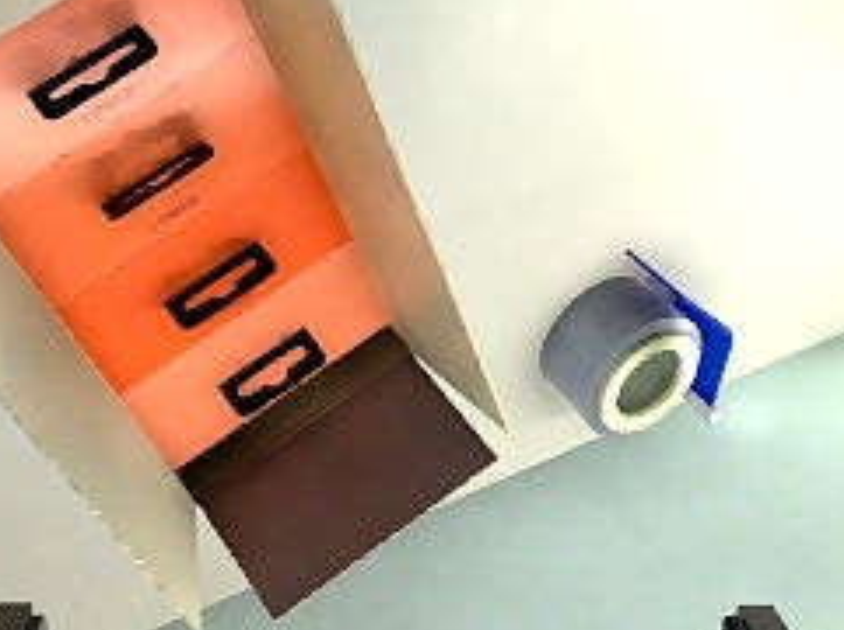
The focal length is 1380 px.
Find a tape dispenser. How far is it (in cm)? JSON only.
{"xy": [621, 327], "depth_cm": 90.0}
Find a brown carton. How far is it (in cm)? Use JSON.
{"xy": [358, 460], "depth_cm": 55.1}
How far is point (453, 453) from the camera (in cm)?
54.4
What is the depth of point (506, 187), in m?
0.836
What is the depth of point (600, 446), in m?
1.037
